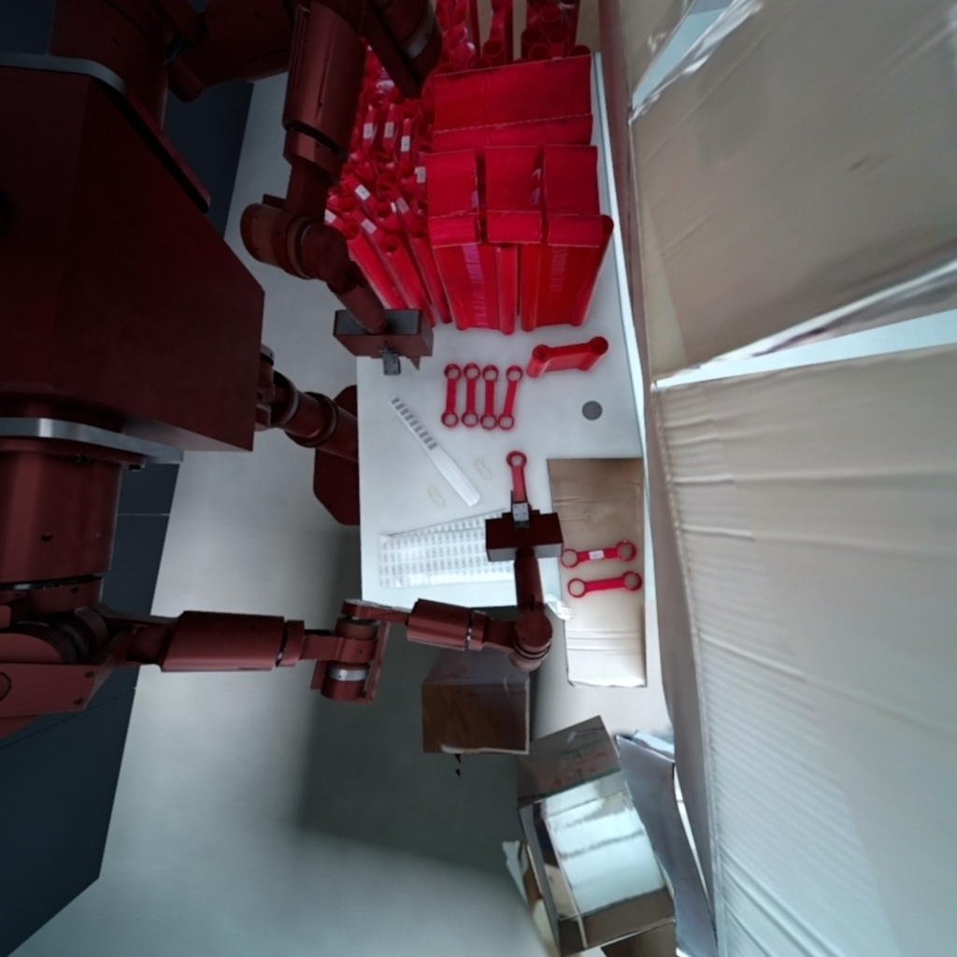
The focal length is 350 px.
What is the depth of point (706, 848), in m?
0.317
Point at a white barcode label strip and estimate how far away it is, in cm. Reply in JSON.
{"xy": [461, 489], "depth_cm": 79.4}
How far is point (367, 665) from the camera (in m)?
0.555
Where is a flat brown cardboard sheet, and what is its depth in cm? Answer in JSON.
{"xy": [602, 646], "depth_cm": 72.6}
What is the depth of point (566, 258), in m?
0.617
